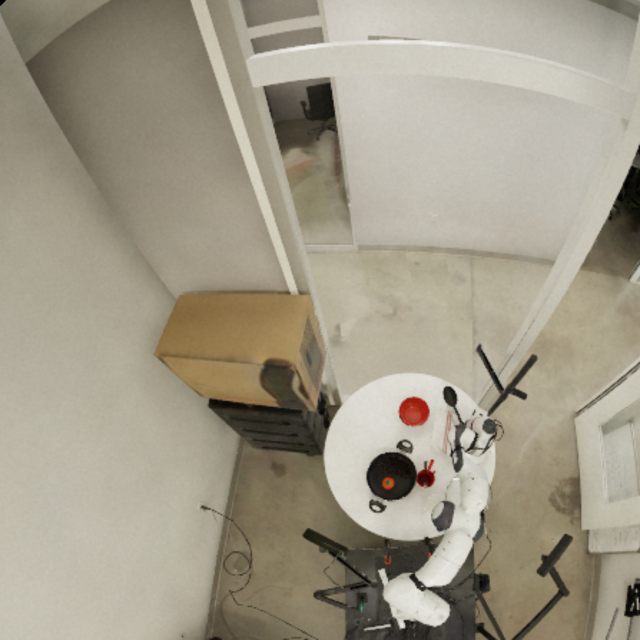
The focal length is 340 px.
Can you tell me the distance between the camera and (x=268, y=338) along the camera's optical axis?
1273 mm

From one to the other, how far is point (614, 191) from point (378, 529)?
1.695m

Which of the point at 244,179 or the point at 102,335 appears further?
the point at 102,335

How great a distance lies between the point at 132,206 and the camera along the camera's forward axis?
3.762 feet

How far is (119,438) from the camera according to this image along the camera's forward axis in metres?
1.209

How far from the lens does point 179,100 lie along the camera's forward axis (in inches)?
30.97

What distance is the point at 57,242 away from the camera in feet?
3.003

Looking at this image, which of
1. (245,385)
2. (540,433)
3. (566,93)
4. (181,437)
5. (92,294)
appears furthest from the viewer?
(540,433)

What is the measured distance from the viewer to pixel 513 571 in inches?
61.90

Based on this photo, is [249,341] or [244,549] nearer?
[249,341]

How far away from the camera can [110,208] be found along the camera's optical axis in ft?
3.788

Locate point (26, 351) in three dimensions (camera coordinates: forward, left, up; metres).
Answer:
(0.797, 0.947, -0.060)

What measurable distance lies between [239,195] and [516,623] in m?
2.951

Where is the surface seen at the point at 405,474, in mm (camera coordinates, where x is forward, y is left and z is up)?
(1495, -424, -753)

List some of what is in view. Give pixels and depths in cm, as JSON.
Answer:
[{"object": "black pot", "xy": [403, 484], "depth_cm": 148.0}, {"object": "cardboard box", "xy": [289, 367], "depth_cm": 119.3}]

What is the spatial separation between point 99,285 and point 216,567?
2.036 m

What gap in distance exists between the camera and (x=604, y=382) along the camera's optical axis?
221.4 centimetres

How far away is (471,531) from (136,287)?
1667 millimetres
